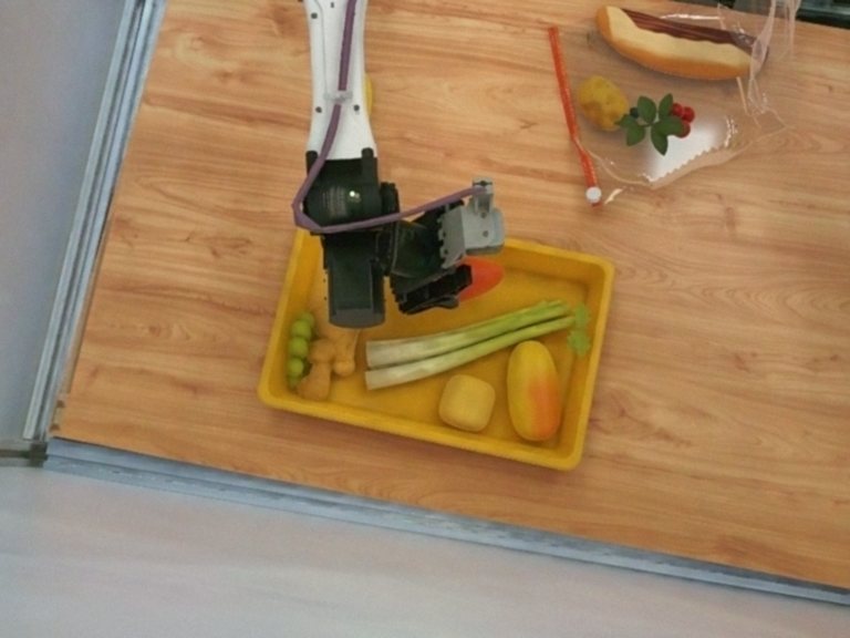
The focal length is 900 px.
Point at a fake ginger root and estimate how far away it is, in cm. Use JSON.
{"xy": [309, 388], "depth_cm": 108.3}
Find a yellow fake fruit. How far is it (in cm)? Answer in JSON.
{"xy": [458, 395], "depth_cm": 105.3}
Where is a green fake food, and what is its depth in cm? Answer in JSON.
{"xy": [296, 366], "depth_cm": 107.7}
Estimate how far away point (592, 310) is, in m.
1.080
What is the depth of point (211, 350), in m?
1.124
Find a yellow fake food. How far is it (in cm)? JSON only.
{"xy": [600, 110], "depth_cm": 112.0}
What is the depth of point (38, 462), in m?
1.148
